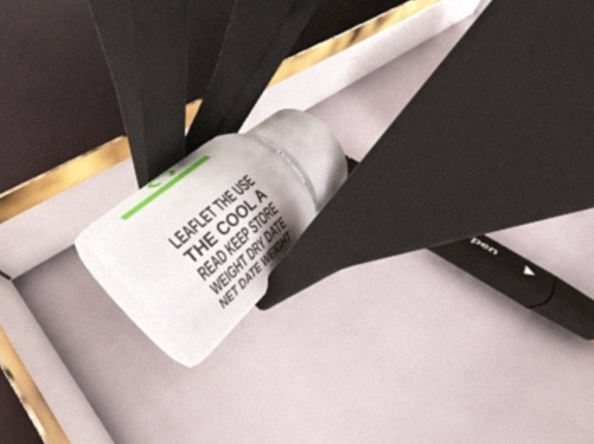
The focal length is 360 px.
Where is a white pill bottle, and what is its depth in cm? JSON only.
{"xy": [185, 290], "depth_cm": 5.7}
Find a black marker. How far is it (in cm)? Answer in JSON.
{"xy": [579, 310], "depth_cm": 13.6}
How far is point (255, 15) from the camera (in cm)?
7.7
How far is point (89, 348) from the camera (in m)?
0.116
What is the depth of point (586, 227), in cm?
17.7
